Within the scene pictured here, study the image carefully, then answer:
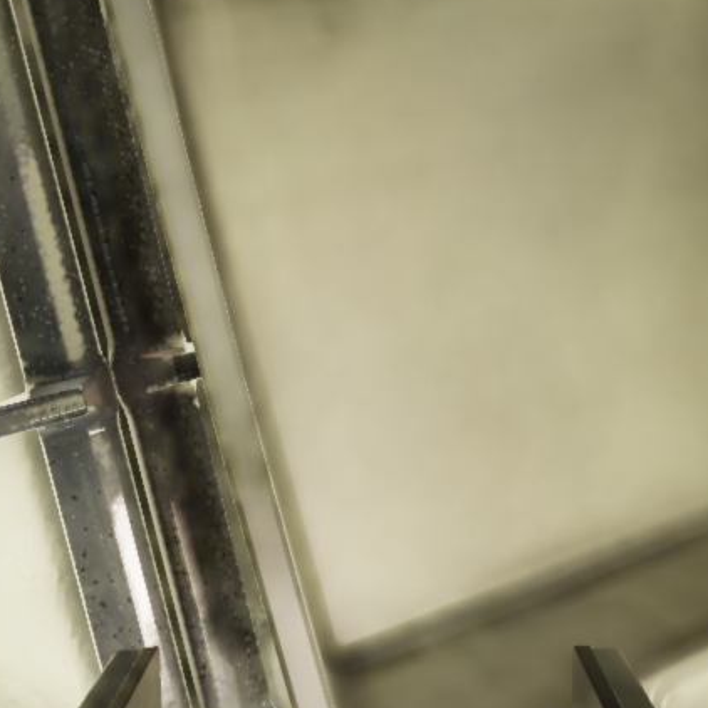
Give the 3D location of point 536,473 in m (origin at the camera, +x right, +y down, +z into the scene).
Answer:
(0.051, 0.033, 0.286)

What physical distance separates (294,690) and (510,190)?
147mm

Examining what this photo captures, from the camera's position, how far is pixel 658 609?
0.875ft

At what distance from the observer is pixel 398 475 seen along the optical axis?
0.272 m

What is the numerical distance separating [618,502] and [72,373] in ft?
0.510

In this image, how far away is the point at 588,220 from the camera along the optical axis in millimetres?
293

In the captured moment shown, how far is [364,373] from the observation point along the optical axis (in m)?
0.269

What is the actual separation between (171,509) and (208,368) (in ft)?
0.265

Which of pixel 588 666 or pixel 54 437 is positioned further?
pixel 54 437

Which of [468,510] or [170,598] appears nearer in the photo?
[468,510]

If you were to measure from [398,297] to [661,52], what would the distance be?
113mm

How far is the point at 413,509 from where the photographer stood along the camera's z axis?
273mm

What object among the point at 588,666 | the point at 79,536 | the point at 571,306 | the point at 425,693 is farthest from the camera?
the point at 571,306

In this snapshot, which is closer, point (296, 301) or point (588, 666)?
point (588, 666)

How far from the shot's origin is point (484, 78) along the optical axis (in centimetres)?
28.2

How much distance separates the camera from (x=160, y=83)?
200 millimetres

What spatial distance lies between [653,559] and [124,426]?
6.16 inches

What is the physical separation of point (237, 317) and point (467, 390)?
0.067m

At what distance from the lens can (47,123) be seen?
29.7 cm

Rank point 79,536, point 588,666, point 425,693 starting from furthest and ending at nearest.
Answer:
1. point 79,536
2. point 425,693
3. point 588,666

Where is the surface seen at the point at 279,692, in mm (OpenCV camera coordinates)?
(-22, 101, 310)

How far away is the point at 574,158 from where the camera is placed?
0.292 metres

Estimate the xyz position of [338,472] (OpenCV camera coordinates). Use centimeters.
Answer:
(-0.4, 3.0, 26.6)
